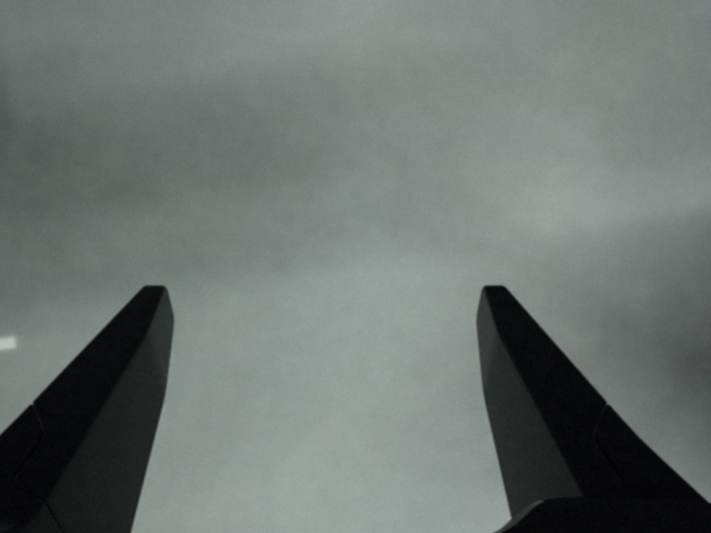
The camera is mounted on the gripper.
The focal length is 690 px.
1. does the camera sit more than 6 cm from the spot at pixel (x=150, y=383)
Yes
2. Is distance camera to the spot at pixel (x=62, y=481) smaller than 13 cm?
Yes
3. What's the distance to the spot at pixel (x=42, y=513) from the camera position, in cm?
8.8
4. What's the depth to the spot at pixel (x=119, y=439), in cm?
11.0
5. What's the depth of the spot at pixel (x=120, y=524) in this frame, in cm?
11.4
